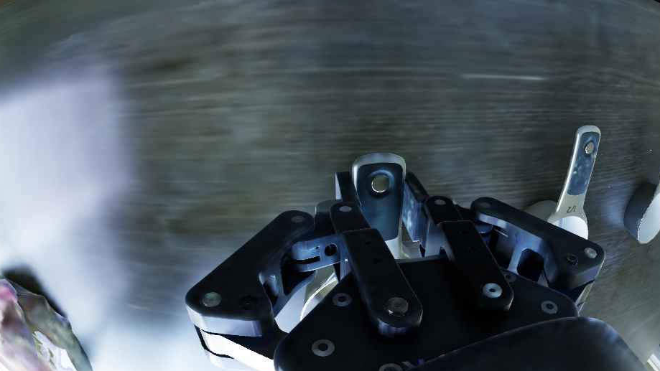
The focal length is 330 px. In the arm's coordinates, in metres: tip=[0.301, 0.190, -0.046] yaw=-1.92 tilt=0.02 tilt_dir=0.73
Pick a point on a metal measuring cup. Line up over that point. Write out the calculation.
Metal measuring cup: pixel (653, 211)
Spot straight below the gripper: (362, 158)
Offset right in the picture ≈ 0.345 m
Offset up in the picture ≈ -0.081 m
Picture right, in the arm's axes = (cos(yaw), sin(yaw)) = (cos(-1.92), sin(-1.92)) = (-0.342, -0.940)
Picture up, in the arm's axes = (-sin(yaw), cos(yaw)) = (0.940, -0.342)
Move = offset right × picture right + offset up × picture up = 0.345 × (-0.342, -0.940) + (-0.081) × (0.940, -0.342) = (-0.194, -0.297) m
Goal = tip + move = (0.301, 0.190) + (-0.194, -0.297) = (0.107, -0.107) m
Length of the move = √((-0.194)² + (-0.297)²) = 0.355 m
Lined up to begin with (within 0.02 m)? 0.355 ≥ 0.02, so no
